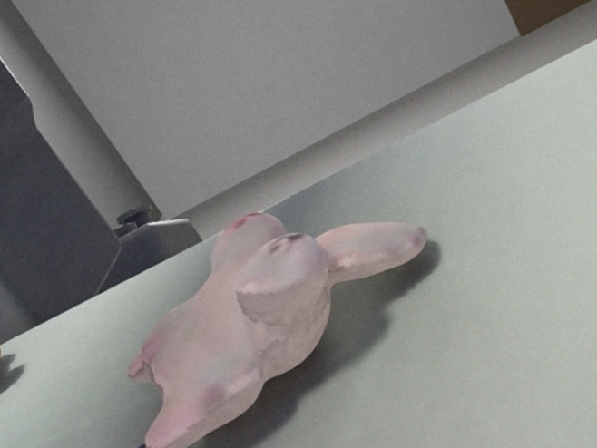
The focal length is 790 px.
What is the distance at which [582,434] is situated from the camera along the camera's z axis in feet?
0.549

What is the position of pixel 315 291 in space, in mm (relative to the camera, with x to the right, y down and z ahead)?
(5, 20, 229)

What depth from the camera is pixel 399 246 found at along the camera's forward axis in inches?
9.94

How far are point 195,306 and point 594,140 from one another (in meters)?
0.149

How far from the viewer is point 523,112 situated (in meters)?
0.327

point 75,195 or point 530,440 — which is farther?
point 75,195

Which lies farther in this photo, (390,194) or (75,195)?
(75,195)

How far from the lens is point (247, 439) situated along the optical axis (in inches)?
9.16

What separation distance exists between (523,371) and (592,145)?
11.1cm

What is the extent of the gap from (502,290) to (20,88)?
42.9 centimetres

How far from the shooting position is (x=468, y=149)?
12.82 inches

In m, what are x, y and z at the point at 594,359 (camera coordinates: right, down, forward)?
(0.070, 0.032, 0.184)

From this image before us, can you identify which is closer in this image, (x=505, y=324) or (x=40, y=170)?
(x=505, y=324)

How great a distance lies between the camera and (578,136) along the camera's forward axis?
28.4 centimetres

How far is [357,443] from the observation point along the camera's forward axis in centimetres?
20.4

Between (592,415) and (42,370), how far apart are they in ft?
0.902

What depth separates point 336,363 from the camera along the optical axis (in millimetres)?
242
